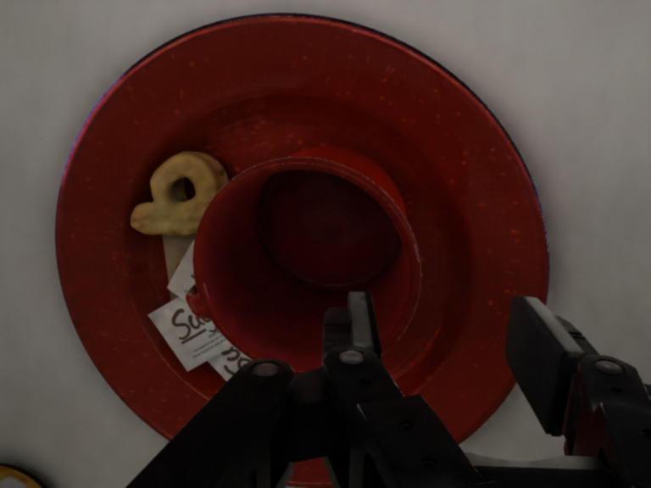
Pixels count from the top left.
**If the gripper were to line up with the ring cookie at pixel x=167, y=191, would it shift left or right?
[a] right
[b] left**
[b] left

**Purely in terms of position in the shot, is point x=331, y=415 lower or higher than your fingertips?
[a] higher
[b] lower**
[b] lower

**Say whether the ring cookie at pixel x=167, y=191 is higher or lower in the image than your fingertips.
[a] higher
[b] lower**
[a] higher

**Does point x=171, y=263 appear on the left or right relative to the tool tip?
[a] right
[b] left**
[b] left

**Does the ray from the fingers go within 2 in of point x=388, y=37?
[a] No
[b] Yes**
[a] No

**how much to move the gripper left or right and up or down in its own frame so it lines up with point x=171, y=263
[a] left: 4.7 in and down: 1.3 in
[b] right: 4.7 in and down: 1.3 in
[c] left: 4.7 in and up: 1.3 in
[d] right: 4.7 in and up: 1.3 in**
[a] left: 4.7 in and down: 1.3 in

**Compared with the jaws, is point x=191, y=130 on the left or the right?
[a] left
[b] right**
[a] left

